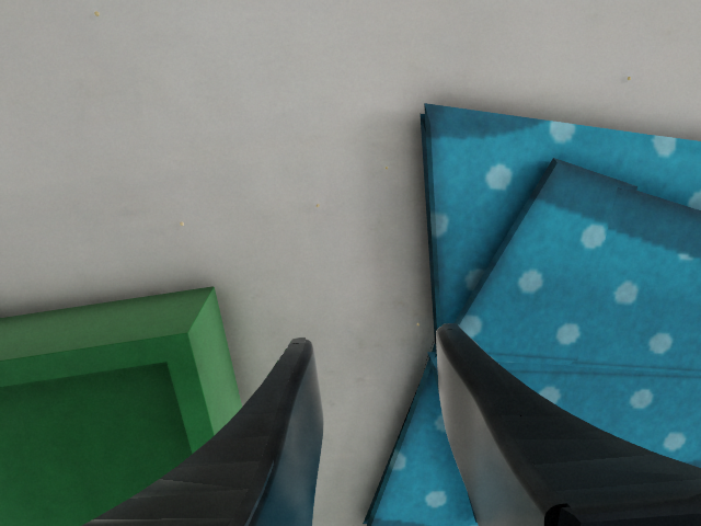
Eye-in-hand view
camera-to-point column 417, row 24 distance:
6.3 inches
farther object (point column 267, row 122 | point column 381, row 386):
point column 381, row 386
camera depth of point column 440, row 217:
6.7 inches
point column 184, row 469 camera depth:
2.9 inches
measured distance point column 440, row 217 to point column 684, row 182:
3.3 inches
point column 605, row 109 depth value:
6.8 inches
